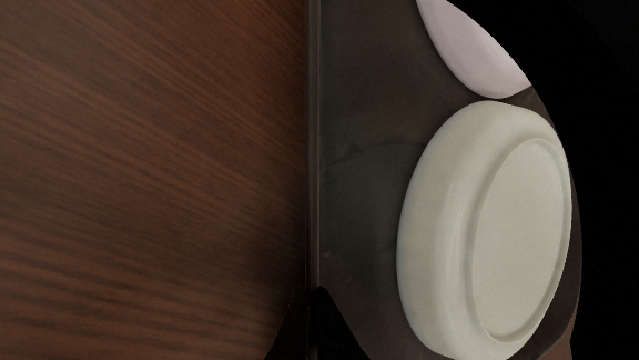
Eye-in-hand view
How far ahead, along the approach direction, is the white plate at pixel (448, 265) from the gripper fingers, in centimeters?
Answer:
2.0 cm
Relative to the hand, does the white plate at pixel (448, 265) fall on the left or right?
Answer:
Right
